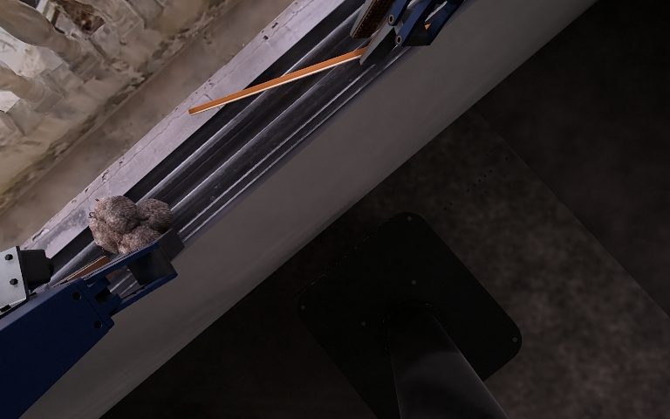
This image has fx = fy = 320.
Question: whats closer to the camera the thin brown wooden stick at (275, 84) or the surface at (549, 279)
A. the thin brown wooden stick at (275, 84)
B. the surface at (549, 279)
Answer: A. the thin brown wooden stick at (275, 84)

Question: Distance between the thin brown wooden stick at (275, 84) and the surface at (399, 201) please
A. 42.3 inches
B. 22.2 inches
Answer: A. 42.3 inches

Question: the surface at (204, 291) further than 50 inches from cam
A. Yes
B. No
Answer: B. No

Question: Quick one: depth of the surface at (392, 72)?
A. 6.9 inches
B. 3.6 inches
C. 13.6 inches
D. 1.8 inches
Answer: C. 13.6 inches

